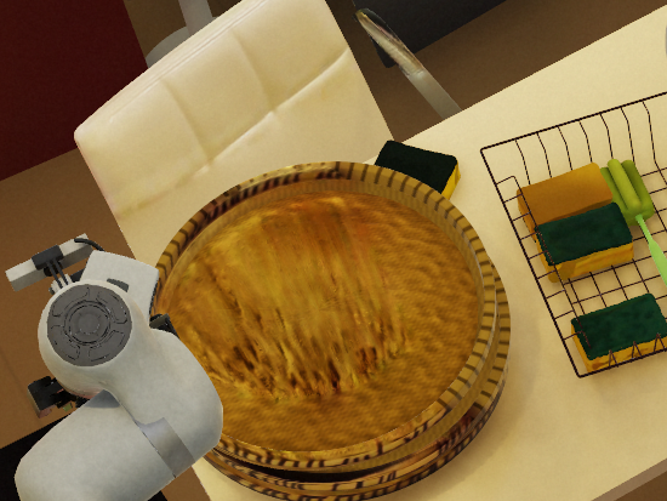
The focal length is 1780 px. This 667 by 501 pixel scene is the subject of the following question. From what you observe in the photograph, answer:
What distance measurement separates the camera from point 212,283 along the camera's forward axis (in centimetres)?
214.7

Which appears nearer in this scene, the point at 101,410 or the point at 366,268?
the point at 101,410

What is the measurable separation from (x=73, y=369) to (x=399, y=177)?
2.722 ft

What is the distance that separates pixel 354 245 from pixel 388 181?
0.098m

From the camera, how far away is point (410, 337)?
2061 mm

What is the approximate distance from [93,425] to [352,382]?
24.91 inches

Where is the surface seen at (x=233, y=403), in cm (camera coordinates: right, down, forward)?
(-11.5, 17.6, 204.8)

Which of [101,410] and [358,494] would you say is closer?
[101,410]

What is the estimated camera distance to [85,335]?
55.75 inches

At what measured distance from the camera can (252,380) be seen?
2.056 m

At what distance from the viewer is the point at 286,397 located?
203.6 centimetres

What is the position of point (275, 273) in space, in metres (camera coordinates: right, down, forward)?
(-0.069, 0.028, 2.136)

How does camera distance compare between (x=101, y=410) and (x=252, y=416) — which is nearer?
(x=101, y=410)

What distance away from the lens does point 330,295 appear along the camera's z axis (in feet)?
6.916

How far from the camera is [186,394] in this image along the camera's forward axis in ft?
4.744

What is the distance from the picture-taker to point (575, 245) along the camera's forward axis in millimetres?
2204

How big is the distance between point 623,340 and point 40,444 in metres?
0.885
